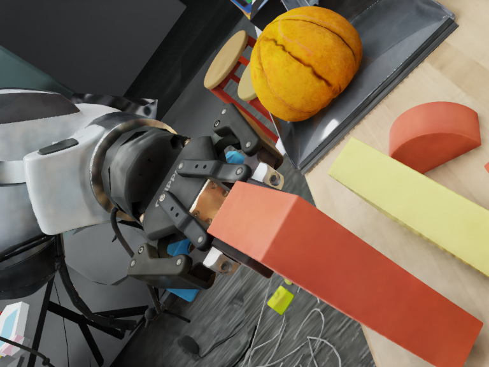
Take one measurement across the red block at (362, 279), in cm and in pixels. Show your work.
Physical size ≈ 16.5 cm
Opposite edges: (226, 198), (473, 345)
Apparent size = √((473 - 226)² + (345 - 198)²) = 287 px
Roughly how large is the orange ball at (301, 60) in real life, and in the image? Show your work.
Physical size ≈ 13.4 cm
Opposite edges: (259, 100), (346, 19)
Apparent size = √((346 - 259)² + (100 - 19)²) = 119 px
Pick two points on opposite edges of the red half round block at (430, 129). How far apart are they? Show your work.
Physical size ≈ 5.2 cm
Opposite edges: (418, 105), (446, 162)
Apparent size = √((446 - 418)² + (162 - 105)²) = 64 px
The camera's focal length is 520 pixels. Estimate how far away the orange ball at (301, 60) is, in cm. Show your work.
Depth = focal length × physical size / apparent size = 520 × 13.4 / 119 = 58.6 cm
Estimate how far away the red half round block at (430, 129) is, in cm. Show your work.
Depth = focal length × physical size / apparent size = 520 × 5.2 / 64 = 42.2 cm
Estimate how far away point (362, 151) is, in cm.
40.6
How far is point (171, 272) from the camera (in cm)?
31.1
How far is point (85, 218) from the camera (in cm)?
40.7
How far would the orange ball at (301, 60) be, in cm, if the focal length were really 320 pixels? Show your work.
Depth = focal length × physical size / apparent size = 320 × 13.4 / 119 = 36.0 cm
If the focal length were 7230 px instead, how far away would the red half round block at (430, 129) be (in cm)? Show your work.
Depth = focal length × physical size / apparent size = 7230 × 5.2 / 64 = 587.4 cm
